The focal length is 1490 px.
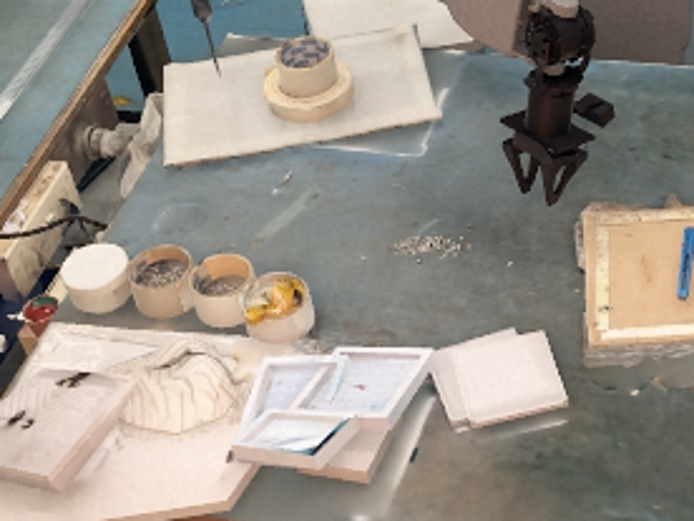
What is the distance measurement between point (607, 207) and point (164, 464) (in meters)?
0.675

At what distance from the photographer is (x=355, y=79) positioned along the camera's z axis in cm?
224.9

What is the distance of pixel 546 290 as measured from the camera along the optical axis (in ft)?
6.184

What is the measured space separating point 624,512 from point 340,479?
0.329m

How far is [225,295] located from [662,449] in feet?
1.922

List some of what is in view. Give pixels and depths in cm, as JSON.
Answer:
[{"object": "off-white slab", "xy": [164, 466], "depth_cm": 174.3}, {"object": "white rectangular slab", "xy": [240, 127], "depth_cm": 220.7}, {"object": "flat whitish box", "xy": [84, 403], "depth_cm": 176.0}]

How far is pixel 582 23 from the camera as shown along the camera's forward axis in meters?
1.763

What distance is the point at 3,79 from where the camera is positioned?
7.959 ft

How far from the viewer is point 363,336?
6.156ft

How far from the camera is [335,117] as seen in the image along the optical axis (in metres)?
2.191

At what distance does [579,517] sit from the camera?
1.616 m

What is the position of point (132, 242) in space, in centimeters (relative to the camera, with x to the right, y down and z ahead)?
(-29.6, -2.3, 208.0)

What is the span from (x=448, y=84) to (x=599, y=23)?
0.283 metres

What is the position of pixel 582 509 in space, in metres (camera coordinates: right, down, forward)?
(0.260, 0.275, 1.623)

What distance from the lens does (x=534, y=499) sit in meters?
1.644
